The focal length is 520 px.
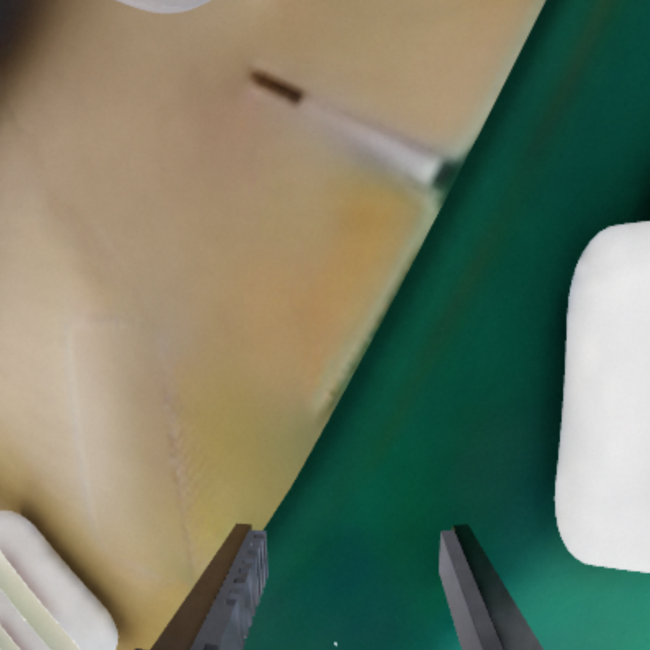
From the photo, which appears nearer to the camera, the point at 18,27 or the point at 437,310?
the point at 437,310

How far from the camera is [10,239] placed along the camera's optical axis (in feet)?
0.820

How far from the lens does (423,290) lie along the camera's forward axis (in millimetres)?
178

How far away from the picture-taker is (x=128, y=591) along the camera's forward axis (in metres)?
0.240

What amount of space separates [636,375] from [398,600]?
0.447 feet

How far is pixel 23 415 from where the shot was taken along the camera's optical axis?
26.0 centimetres

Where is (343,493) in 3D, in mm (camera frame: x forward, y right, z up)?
(201, 6, -67)

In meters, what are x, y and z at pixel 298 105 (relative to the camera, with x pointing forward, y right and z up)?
(0.168, -0.010, 0.075)

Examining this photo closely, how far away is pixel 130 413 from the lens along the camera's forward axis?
219 mm

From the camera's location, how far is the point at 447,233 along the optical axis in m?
0.172

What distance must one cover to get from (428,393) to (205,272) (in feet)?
0.304

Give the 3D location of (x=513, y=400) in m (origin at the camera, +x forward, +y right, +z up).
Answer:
(0.169, 0.063, -0.027)

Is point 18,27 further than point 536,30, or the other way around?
point 18,27

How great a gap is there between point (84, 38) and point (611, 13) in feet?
0.780

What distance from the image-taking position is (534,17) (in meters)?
0.131

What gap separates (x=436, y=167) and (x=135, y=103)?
0.444ft

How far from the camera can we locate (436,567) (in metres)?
0.188

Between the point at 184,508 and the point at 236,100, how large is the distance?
0.167m

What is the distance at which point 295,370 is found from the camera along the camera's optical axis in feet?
0.591

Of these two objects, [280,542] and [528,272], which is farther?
[280,542]

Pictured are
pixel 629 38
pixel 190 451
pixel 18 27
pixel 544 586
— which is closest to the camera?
pixel 629 38

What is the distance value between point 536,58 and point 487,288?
82 mm

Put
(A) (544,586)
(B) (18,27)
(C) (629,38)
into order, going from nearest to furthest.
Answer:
(C) (629,38)
(A) (544,586)
(B) (18,27)
